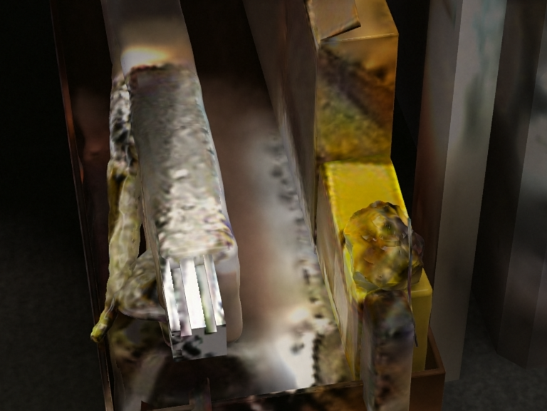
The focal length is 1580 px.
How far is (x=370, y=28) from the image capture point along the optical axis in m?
1.063

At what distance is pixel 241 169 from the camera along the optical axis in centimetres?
125.9

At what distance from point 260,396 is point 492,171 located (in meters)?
0.362

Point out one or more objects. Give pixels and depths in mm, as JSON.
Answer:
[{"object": "long grey bar", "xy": [176, 173], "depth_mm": 1111}]

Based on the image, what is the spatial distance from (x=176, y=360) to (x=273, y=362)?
4.04 inches

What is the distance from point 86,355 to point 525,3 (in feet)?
1.642

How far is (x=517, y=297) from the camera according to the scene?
1331 mm

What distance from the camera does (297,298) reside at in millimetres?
1158

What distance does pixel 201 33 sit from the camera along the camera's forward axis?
1.387 metres

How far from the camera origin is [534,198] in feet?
4.102

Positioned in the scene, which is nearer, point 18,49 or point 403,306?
point 403,306

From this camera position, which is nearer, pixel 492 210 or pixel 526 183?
pixel 526 183

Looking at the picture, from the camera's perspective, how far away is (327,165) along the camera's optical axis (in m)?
1.124

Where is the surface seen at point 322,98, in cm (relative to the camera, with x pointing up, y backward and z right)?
(7.3, -108.6, 3.4)

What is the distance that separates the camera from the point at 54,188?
1.548 metres

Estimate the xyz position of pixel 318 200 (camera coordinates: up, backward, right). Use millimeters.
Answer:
(3, -1146, 33)

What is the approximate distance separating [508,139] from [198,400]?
14.47 inches

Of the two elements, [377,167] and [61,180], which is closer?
[377,167]
